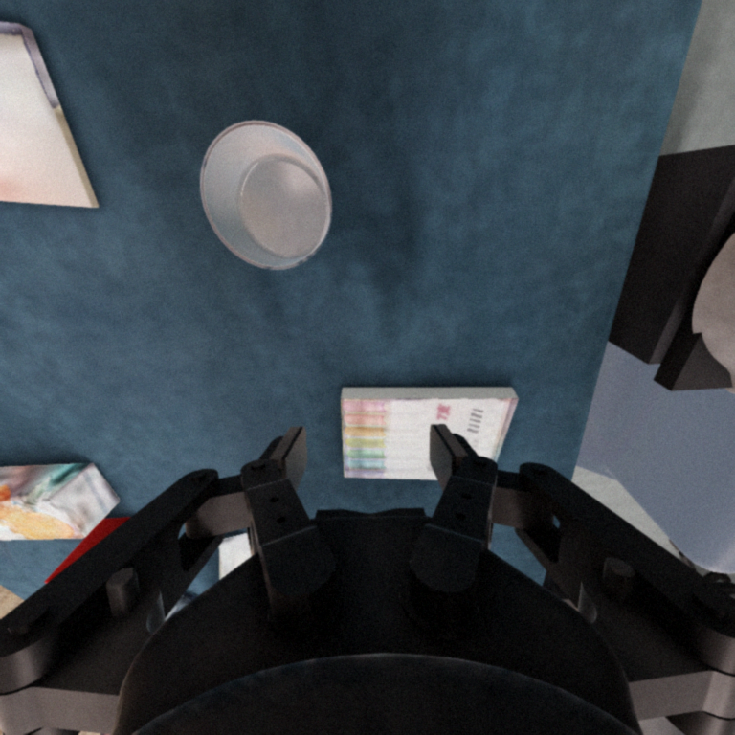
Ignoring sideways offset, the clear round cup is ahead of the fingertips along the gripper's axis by 5 centimeters.
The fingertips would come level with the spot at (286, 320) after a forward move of 7 centimeters.
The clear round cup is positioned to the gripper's left.
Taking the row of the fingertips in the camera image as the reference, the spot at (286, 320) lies above it.
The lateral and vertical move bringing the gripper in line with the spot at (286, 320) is 6 centimeters to the left and 6 centimeters up.
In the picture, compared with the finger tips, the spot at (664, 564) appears lower.
